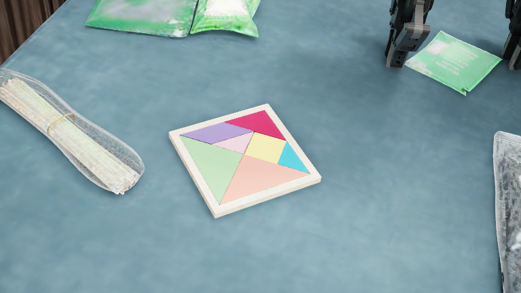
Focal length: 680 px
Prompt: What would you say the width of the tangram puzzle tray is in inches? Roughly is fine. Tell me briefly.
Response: Best guess: 5 in.

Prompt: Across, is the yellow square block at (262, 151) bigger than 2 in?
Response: no

